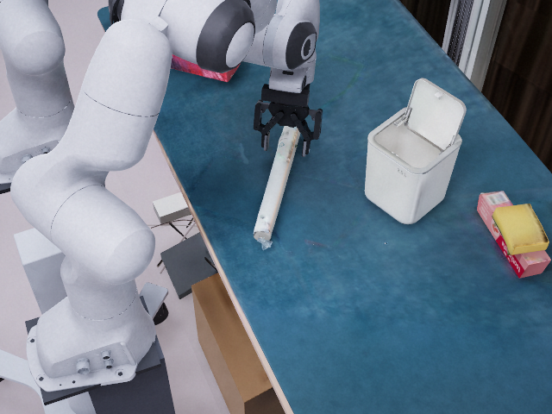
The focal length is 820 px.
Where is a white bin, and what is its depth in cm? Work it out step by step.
Location: (393, 165)
Edges: (390, 215), (432, 82)
Size in the image = √((432 − 390)² + (215 − 82)²) = 139 px
Actual size ≈ 27.3 cm
Depth = focal length × actual size ÷ size in the image = 820 × 27.3 ÷ 139 = 161.1 cm
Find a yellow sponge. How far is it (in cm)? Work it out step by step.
Location: (519, 220)
Edges: (502, 236), (539, 221)
Size in the image = √((539 − 502)² + (236 − 221)²) = 40 px
Actual size ≈ 7.5 cm
Depth = focal length × actual size ÷ size in the image = 820 × 7.5 ÷ 40 = 153.8 cm
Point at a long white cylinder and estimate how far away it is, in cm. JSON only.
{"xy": [272, 196], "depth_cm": 161.7}
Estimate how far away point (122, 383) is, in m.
1.438
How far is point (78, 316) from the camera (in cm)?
131.8
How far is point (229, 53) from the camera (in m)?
1.098
